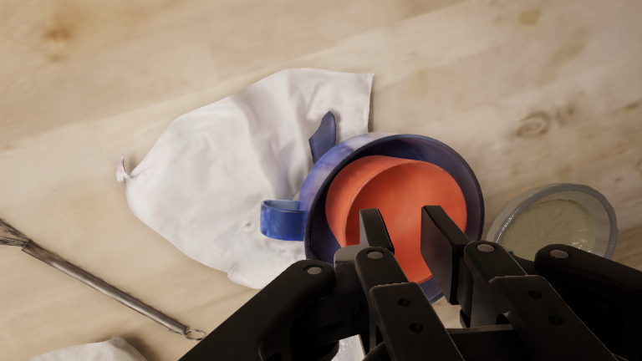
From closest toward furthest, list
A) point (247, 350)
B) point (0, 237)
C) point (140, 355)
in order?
point (247, 350)
point (0, 237)
point (140, 355)

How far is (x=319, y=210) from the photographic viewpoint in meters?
0.267

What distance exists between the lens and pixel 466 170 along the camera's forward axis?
236 millimetres

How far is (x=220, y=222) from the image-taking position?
0.258m

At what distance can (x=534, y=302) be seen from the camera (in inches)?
3.53

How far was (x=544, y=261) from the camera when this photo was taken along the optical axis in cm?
11.4

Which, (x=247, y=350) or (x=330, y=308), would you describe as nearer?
(x=247, y=350)

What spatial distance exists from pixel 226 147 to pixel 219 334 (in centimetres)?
16.6

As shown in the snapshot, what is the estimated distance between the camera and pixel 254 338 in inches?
3.50

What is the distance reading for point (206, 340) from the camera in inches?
3.52

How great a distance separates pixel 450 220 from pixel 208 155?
15.1 cm

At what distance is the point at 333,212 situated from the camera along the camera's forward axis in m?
0.240

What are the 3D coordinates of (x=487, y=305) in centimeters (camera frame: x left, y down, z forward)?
(-4.2, 3.1, 10.5)

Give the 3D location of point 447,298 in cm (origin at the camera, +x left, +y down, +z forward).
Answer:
(-4.2, 3.9, 13.7)

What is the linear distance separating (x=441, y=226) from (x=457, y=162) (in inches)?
4.11

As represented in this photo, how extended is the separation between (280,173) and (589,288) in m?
0.177

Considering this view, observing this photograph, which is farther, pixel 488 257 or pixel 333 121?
pixel 333 121
